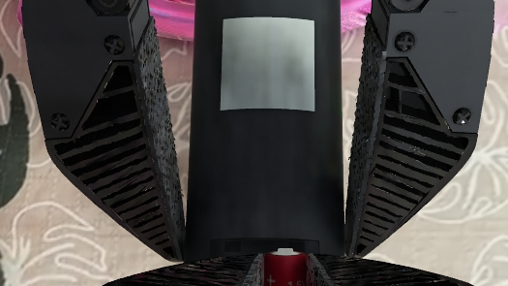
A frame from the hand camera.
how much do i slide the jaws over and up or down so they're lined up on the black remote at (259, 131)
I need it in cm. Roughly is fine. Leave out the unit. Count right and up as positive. (-1, 3)
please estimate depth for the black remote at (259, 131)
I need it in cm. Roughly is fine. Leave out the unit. 19
